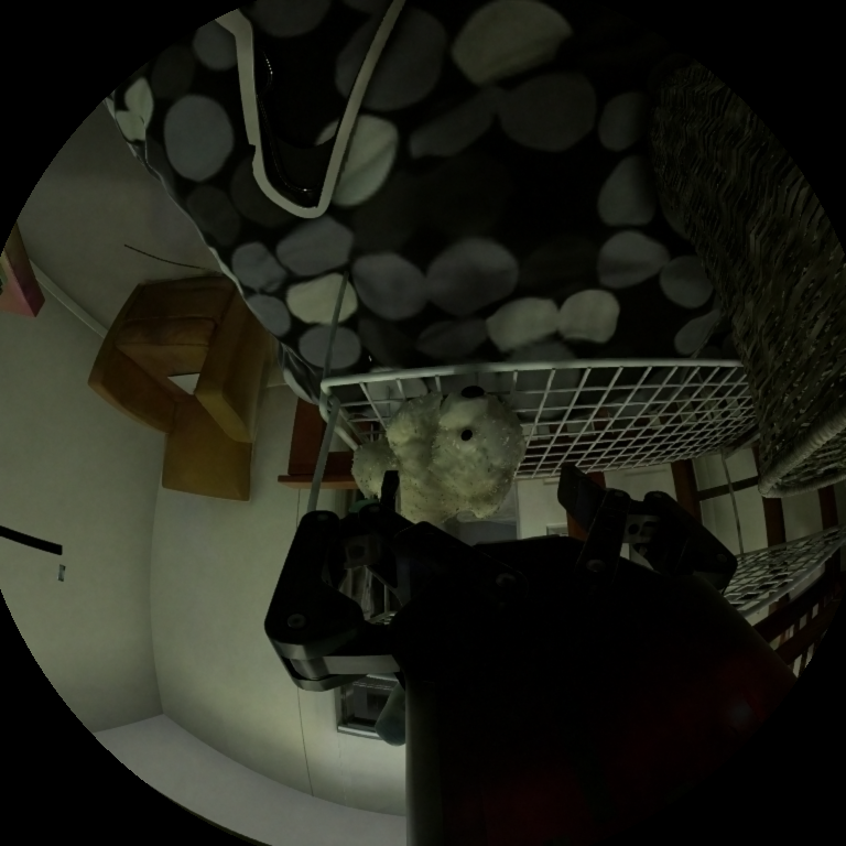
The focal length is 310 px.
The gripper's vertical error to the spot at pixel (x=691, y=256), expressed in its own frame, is 0.192 meters up.
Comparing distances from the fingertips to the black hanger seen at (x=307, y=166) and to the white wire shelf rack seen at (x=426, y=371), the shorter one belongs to the white wire shelf rack.
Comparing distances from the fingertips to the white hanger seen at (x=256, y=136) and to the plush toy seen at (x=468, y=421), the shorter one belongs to the plush toy.
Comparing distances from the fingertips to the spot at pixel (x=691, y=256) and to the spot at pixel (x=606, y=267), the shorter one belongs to the spot at pixel (x=606, y=267).
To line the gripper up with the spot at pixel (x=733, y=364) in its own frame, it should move 0.237 meters right and 0.076 meters up.
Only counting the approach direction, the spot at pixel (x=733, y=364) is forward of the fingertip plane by 0.016 meters.
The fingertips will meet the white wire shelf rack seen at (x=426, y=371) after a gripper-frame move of 0.027 meters left, 0.051 meters up and 0.054 meters forward.
